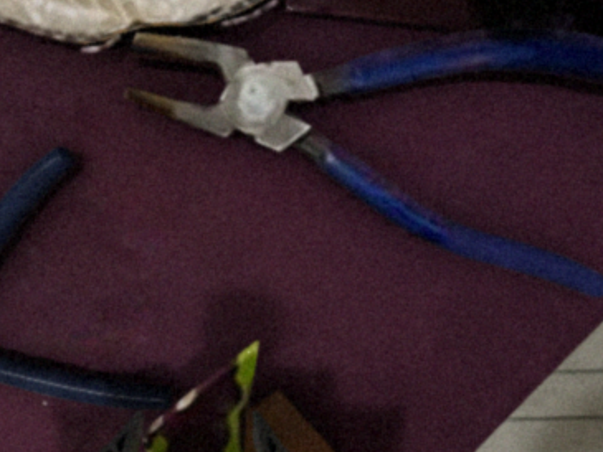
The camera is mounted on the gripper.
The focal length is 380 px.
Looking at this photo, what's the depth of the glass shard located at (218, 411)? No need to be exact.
That's 12 cm.
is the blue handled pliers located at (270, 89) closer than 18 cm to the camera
Yes.
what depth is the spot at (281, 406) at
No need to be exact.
It's about 17 cm away.
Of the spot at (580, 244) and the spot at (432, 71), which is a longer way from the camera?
the spot at (580, 244)
